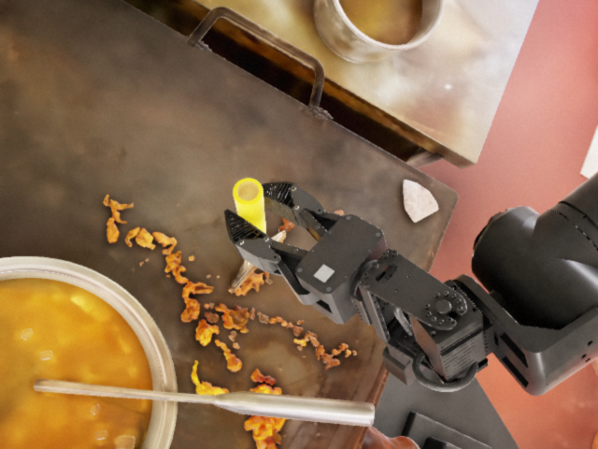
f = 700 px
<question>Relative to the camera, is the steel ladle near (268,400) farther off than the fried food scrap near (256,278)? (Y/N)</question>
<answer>N.</answer>
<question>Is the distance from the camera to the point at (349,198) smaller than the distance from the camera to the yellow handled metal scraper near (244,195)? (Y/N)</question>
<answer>N.</answer>
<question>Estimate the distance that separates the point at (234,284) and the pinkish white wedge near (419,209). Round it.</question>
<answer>About 11 inches.</answer>
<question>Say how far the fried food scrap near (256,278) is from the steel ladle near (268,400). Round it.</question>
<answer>About 8 inches.</answer>
